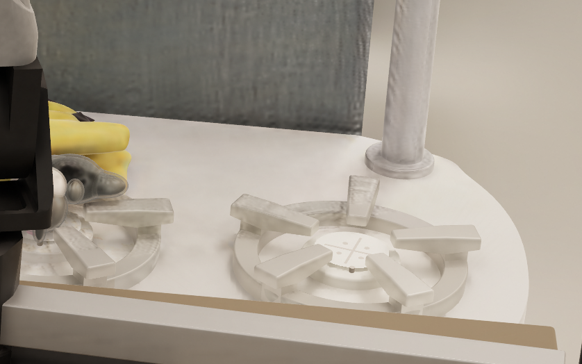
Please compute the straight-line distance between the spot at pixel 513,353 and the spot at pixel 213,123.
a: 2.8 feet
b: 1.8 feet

b

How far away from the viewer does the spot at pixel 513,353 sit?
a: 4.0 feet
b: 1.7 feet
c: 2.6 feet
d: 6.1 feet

a

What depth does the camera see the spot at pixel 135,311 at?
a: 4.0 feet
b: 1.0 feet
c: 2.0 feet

a

